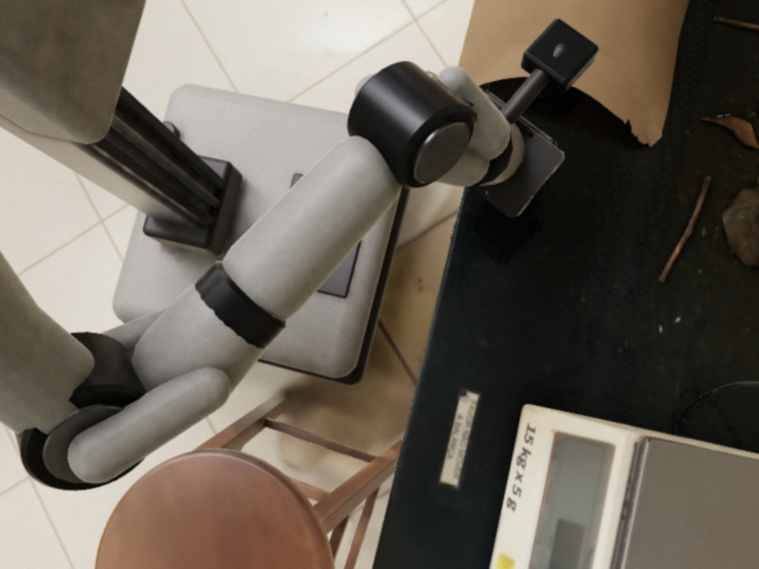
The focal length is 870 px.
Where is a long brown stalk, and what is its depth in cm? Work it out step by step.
Position in the image: (698, 208)
Opposite edges: (662, 282), (710, 177)
Apparent span = sqrt((710 - 662)^2 + (282 - 177)^2) = 115 px
Actual span: about 10.4 cm
Depth = focal length * actual span / apparent span = 870 * 10.4 / 115 = 78.7 cm
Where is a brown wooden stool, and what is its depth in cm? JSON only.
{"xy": [191, 522], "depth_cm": 102.5}
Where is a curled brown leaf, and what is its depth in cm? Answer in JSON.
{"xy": [739, 123], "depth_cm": 77.6}
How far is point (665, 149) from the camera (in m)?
0.790
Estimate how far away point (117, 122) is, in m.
1.065
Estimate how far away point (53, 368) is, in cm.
51.0
